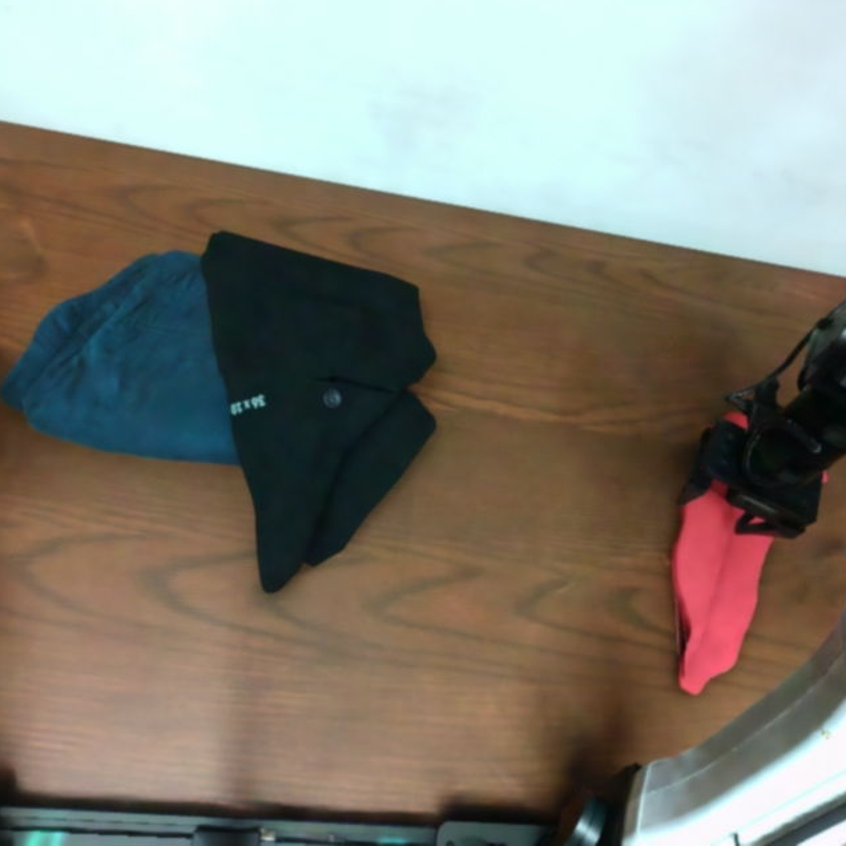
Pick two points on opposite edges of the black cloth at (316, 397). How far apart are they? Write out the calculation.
Physical span ≈ 17.9 cm
Endpoints: (230, 415), (422, 376)
Span in pixels = √((422 - 230)² + (415 - 376)²) = 196 px
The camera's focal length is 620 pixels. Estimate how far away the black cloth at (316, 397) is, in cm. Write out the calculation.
Depth = focal length · physical span / span in pixels = 620 · 17.9 / 196 = 56.6 cm
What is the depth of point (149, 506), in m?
0.572
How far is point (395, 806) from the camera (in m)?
0.483
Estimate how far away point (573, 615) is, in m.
0.592
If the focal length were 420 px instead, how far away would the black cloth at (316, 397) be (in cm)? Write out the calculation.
Depth = focal length · physical span / span in pixels = 420 · 17.9 / 196 = 38.4 cm
